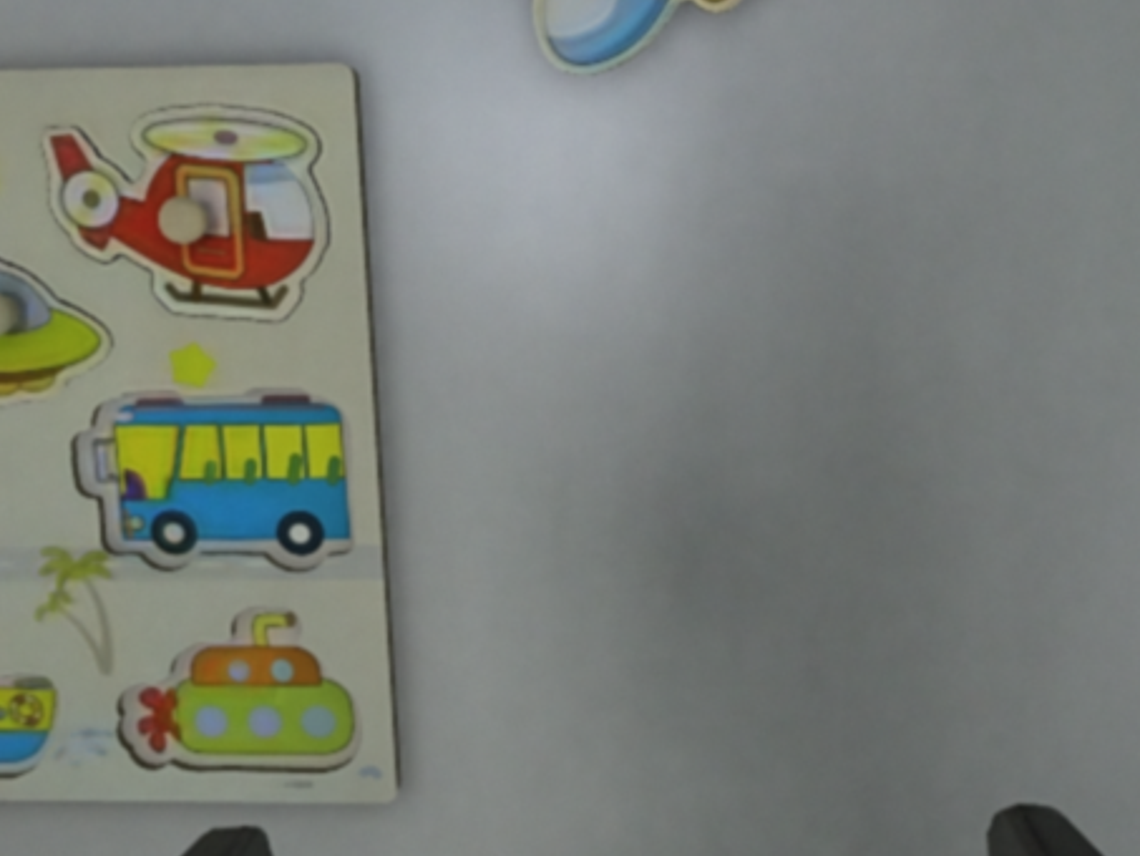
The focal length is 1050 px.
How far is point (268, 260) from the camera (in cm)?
30.1
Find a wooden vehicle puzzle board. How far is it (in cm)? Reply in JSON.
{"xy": [114, 625], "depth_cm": 32.0}
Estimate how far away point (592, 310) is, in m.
0.31
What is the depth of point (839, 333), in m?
0.30
